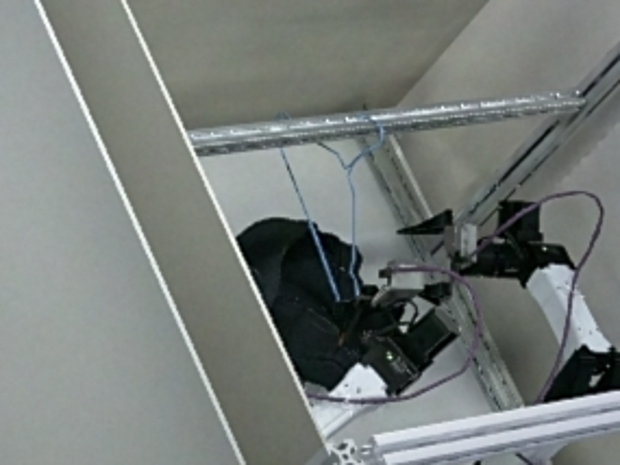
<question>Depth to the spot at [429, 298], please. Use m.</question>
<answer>Looks like 4.37 m.</answer>
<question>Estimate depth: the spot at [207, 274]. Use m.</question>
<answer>3.32 m.</answer>
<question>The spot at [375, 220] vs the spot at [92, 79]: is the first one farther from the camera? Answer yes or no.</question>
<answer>yes</answer>
